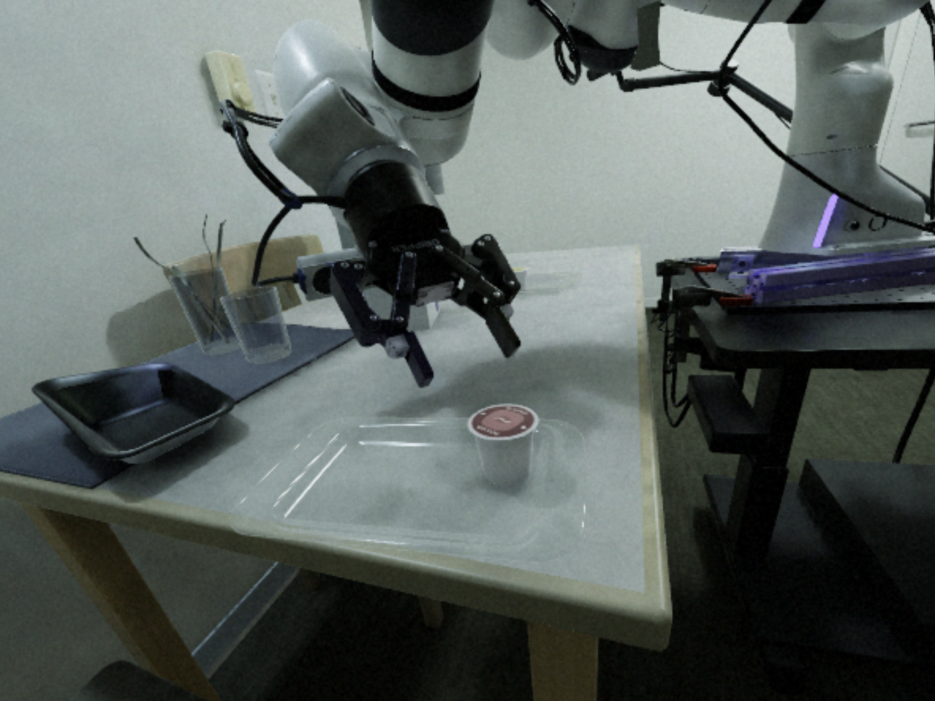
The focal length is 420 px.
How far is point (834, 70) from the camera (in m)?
0.601
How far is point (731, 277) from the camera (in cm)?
80.9
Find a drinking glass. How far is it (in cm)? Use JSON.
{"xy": [266, 318], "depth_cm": 59.8}
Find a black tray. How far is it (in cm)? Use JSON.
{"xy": [141, 410], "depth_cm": 50.2}
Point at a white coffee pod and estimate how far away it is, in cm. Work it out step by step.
Location: (508, 447)
Endpoints: (493, 484), (506, 403)
Span in pixels = sqrt((506 - 493)**2 + (484 - 403)**2) = 82 px
Real span ~ 6.0 cm
Depth = focal length * real span / span in pixels = 420 * 6.0 / 82 = 30.7 cm
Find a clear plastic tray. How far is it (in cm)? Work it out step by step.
Location: (382, 478)
Endpoints: (251, 486), (588, 492)
Span in pixels = sqrt((588 - 251)**2 + (492 - 486)**2) = 337 px
Real span ~ 24.1 cm
Depth = focal length * real span / span in pixels = 420 * 24.1 / 337 = 30.0 cm
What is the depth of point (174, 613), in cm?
92.3
